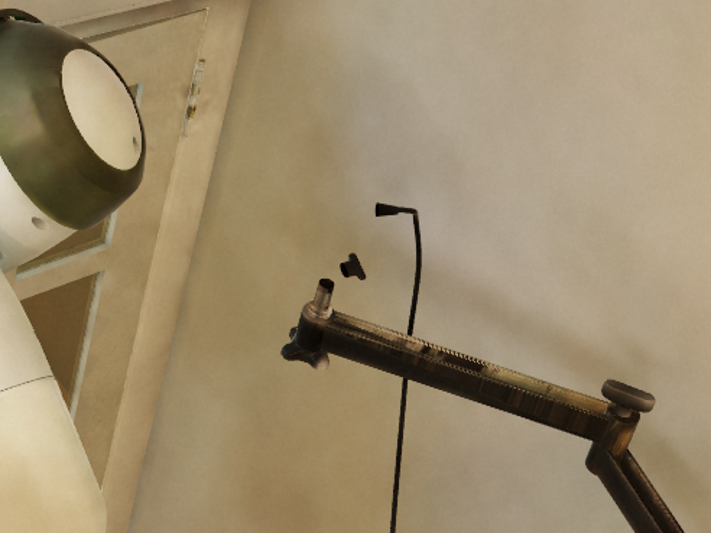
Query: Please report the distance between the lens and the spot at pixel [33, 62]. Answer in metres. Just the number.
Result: 1.18
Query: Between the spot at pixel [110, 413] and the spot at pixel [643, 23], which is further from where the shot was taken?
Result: spot at pixel [110, 413]
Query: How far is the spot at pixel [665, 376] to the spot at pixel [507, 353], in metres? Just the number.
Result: 0.17
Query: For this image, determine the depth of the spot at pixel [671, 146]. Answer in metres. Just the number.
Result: 1.65
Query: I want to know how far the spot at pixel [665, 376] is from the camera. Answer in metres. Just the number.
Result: 1.72
